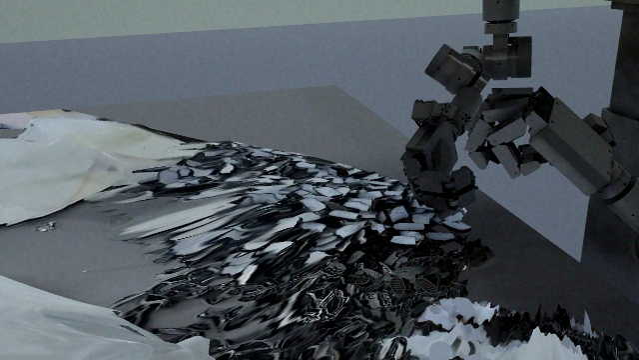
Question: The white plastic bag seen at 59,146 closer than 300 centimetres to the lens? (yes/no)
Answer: Yes

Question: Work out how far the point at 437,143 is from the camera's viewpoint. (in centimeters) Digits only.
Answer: 104.0

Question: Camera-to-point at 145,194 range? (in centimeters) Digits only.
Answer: 144.2

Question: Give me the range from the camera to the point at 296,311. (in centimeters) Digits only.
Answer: 99.1

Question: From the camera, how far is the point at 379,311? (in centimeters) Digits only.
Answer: 101.3

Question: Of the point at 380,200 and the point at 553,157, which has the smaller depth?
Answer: point at 553,157

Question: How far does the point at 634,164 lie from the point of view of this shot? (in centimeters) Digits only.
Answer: 110.5

